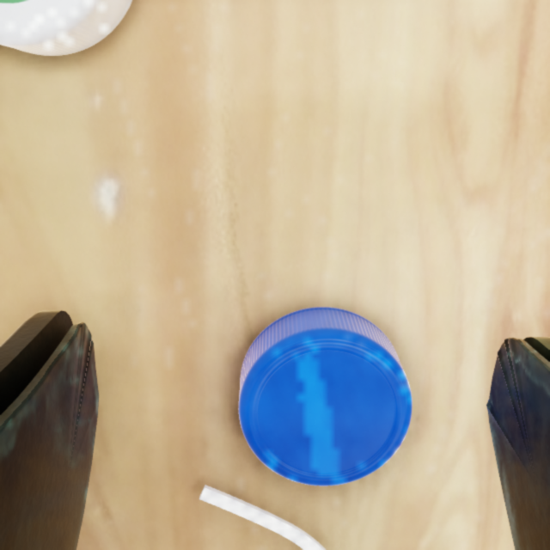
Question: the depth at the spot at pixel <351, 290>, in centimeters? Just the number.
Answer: 11

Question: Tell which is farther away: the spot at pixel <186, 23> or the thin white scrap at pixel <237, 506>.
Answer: thin white scrap at pixel <237, 506>

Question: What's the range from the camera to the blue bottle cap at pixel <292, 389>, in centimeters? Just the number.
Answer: 10

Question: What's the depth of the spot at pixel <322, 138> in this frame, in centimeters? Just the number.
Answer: 10

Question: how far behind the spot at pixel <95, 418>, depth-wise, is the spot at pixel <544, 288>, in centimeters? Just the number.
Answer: 3

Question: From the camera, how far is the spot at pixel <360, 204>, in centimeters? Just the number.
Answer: 10

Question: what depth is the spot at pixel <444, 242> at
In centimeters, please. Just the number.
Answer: 10

